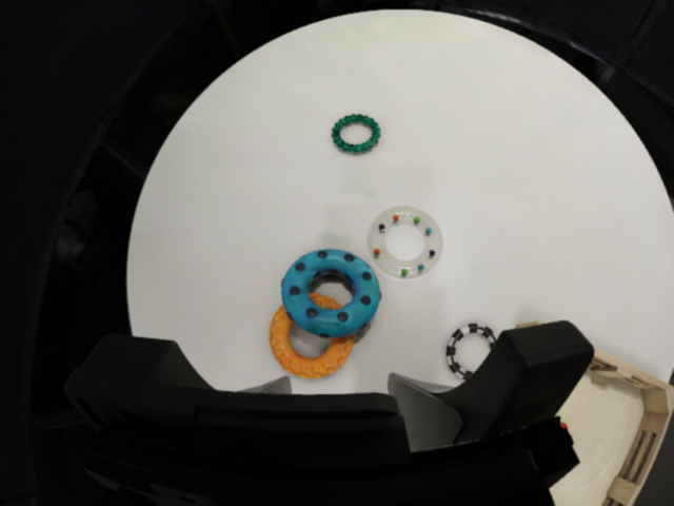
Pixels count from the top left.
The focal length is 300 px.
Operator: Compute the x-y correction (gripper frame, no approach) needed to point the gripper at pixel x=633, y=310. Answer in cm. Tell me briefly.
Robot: Shift 40.2 cm to the right and 5.4 cm down.
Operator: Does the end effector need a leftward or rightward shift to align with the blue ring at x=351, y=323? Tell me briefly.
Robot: Easy: right.
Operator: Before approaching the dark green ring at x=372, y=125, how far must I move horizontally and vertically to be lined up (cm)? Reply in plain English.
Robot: Needs 5.0 cm to the right and 11.7 cm up to point at the dark green ring at x=372, y=125.
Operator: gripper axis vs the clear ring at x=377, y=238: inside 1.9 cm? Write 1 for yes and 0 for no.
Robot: 0
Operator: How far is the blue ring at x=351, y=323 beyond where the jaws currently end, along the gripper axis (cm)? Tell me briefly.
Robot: About 10.0 cm along the axis.
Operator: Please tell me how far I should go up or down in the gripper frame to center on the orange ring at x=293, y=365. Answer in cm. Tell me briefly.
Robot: The gripper should go 9.2 cm down.
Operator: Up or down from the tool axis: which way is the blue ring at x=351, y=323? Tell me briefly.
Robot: It's down.
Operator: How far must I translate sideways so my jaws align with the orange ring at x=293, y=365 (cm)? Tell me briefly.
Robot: About 4.2 cm to the left.
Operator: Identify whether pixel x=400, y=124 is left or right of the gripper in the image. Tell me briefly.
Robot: Pixel x=400, y=124? right.
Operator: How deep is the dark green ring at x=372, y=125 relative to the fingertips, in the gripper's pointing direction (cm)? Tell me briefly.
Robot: About 29.3 cm, forward only.
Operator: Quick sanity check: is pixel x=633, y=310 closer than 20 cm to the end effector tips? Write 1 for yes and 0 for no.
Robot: 0
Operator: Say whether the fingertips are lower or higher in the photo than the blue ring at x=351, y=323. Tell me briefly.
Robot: In the photo, the fingertips appear lower than the blue ring at x=351, y=323.
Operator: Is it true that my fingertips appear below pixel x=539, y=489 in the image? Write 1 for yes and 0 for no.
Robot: 0.
